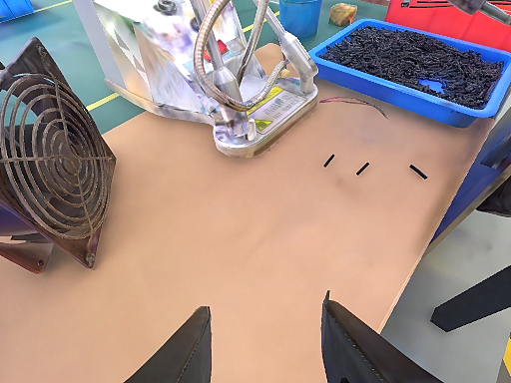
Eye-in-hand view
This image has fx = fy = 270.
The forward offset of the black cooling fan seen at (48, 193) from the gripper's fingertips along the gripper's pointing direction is 11 centimeters.
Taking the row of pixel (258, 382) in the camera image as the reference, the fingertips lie above it.
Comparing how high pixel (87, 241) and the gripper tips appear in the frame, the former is higher.
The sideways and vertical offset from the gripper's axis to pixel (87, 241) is 13 centimeters to the left and 4 centimeters down.
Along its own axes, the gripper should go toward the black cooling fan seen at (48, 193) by 14 centimeters to the left and 0 centimeters up.
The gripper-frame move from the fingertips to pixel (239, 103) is 2 centimeters to the left, 6 centimeters up and 16 centimeters forward.
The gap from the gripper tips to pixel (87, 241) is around 18 centimeters.
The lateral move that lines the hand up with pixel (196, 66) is 5 centimeters to the left.
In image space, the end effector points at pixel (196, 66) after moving up.
